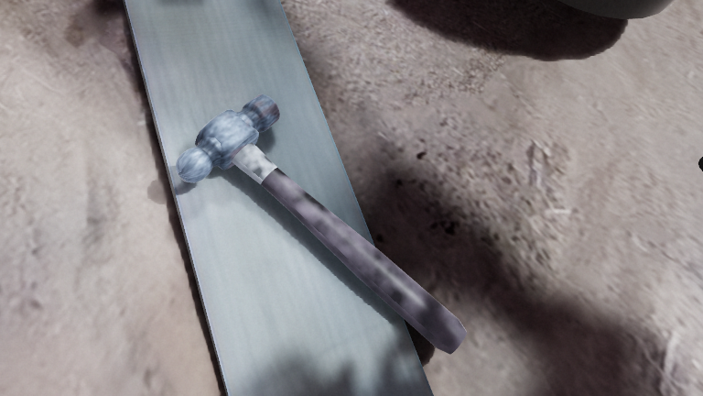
Depth reading at point column 229, row 370? Measure in centimetres. Roughly is fine. 37 cm
Depth reading at the ball peen hammer located at column 216, row 137? Measure in centimetres. Roughly is fine. 41 cm
Depth reading at point column 702, row 159? Measure in centimetres. Roughly is fine. 27 cm
Depth reading at point column 378, row 275? Measure in centimetres. Roughly is fine. 41 cm
Depth reading at point column 293, row 178? Measure in centimetres. Roughly is fine. 45 cm
Depth reading at point column 249, row 181? Measure in centimetres. Roughly is fine. 44 cm
i need the depth for point column 313, row 230
Measure in centimetres. Roughly is fine. 42 cm
